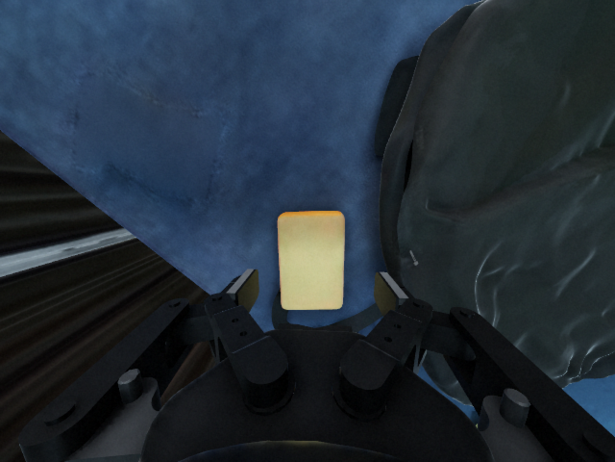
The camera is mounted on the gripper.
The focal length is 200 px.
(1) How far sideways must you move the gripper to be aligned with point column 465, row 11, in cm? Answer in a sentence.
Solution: The left/right gap between the gripper fingers and point column 465, row 11 measures 11.4 centimetres right.
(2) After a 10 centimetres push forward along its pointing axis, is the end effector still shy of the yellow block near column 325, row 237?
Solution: No
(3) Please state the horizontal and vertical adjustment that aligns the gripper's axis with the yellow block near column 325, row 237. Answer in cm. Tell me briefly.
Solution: It's 0.9 centimetres right and 2.0 centimetres up.
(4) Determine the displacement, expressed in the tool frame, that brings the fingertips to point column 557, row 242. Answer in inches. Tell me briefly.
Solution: Shift 8.9 inches right, 0.8 inches up and 1.9 inches forward.
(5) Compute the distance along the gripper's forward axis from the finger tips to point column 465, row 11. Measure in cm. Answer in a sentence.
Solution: Depth-wise, along the approach, point column 465, row 11 lies in front of the fingers by 4.9 centimetres.
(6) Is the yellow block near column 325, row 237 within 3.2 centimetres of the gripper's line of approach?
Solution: Yes
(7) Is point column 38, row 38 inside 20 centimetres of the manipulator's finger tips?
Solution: No
